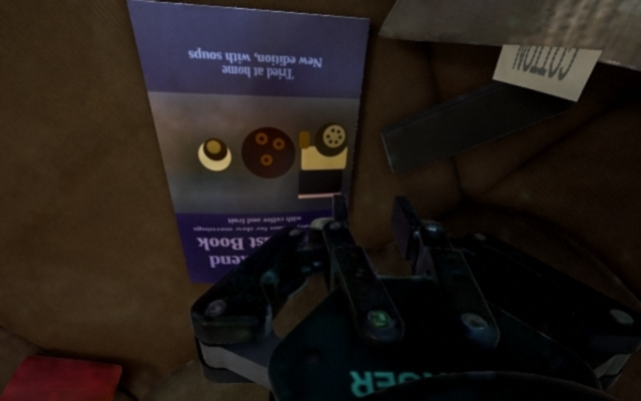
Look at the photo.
- the point at 630,127 distance from the dark grey block at 427,138 (inches): 6.0
- straight-line distance the point at 202,195 to the point at 13,91 (inches): 5.5
- the dark grey block at 427,138 z-depth (inches): 8.9
- the point at 13,91 depth estimate (inches): 7.5
- the point at 630,127 distance from viewpoint (inches): 8.4
- Euclidean the point at 346,105–the point at 278,191 (inches): 3.5
- the point at 202,195 distance to camera (inches): 9.1
- the point at 385,216 depth estimate (inches): 10.9
